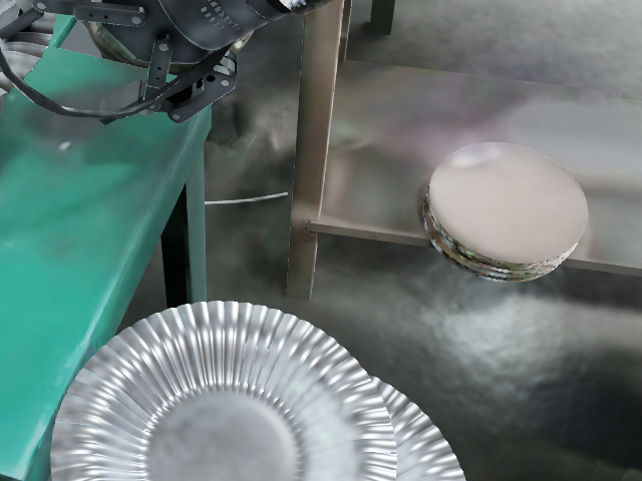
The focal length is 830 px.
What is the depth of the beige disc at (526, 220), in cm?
117.8
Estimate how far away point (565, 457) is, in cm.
129.9
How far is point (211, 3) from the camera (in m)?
0.466
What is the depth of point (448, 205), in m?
1.219
